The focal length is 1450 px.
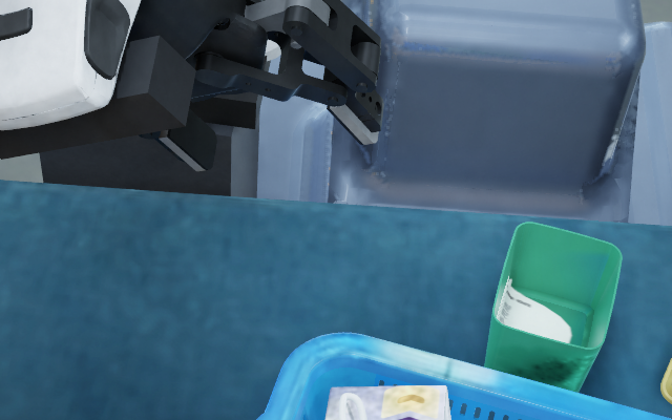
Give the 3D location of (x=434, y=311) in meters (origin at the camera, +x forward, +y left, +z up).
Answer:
(0.919, -0.062, -0.064)

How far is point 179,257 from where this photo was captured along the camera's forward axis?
932 mm

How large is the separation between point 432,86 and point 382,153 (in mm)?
87

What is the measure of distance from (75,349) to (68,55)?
399 mm

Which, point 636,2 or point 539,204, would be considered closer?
point 636,2

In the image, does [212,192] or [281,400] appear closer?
[281,400]

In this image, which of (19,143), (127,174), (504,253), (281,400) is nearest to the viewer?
(19,143)

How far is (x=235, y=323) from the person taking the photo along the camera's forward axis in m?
0.903

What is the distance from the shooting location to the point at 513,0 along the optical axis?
1075 mm

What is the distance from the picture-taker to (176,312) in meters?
0.905

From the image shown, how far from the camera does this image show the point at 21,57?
525mm

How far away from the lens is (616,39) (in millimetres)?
1064

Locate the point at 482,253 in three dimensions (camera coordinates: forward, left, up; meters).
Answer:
(0.951, -0.096, -0.029)

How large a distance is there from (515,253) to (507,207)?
28.9 centimetres

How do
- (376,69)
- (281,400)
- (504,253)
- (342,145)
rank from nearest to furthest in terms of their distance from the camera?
1. (376,69)
2. (281,400)
3. (504,253)
4. (342,145)

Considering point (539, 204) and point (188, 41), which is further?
point (539, 204)

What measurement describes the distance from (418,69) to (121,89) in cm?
56.7

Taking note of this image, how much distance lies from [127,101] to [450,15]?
0.565m

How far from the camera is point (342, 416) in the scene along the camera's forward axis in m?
0.749

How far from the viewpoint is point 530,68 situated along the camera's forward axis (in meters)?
1.073

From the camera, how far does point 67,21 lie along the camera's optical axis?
0.518 meters

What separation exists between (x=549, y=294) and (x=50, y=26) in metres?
0.485

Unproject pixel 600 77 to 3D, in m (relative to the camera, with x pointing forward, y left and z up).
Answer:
(1.077, -0.196, 0.099)
